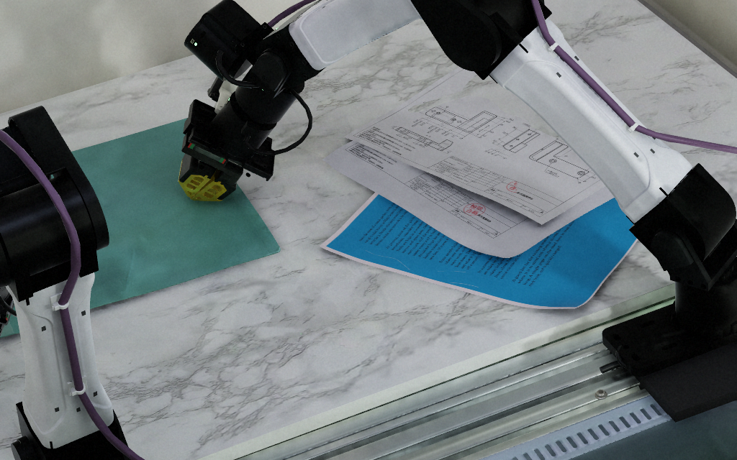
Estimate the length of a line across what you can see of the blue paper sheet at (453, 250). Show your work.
Real size ≈ 31.4 cm
Endpoints: (323, 248), (627, 254)
Size in pixels = √((627 - 323)² + (254 - 248)²) = 304 px
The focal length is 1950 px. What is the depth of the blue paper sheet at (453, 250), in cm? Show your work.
Distance = focal length · real size / size in pixels = 1950 · 31.4 / 304 = 201.4 cm
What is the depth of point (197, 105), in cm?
209.0
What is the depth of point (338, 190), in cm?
212.8
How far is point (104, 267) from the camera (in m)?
2.047
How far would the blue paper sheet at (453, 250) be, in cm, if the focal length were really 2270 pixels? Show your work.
Distance = focal length · real size / size in pixels = 2270 · 31.4 / 304 = 234.5 cm
